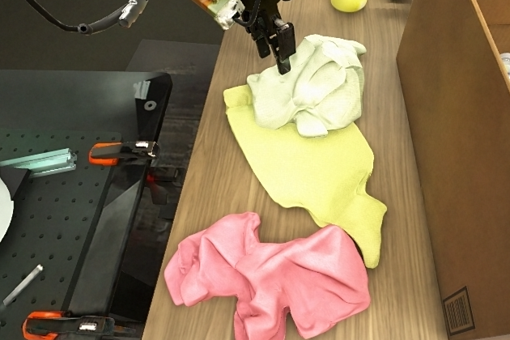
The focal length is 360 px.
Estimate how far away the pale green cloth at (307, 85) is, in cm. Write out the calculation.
Physical span ≈ 19.9 cm
Edges: (247, 81), (363, 89)
Span in pixels = sqrt((363 - 247)^2 + (89 - 81)^2) = 116 px
Distance from the camera = focal length * physical span / span in pixels = 360 * 19.9 / 116 = 61.8 cm
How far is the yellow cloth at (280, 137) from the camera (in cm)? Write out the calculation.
Physical span ≈ 32.6 cm
Edges: (224, 97), (384, 212)
Span in pixels = sqrt((384 - 224)^2 + (212 - 97)^2) = 197 px
Distance from the camera = focal length * physical span / span in pixels = 360 * 32.6 / 197 = 59.6 cm
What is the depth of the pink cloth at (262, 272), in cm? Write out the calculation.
Physical span ≈ 17.6 cm
Edges: (224, 217), (309, 337)
Span in pixels = sqrt((309 - 224)^2 + (337 - 217)^2) = 147 px
Distance from the camera = focal length * physical span / span in pixels = 360 * 17.6 / 147 = 43.1 cm
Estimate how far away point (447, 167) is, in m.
0.44
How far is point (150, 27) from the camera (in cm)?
184.0
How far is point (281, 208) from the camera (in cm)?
54.0
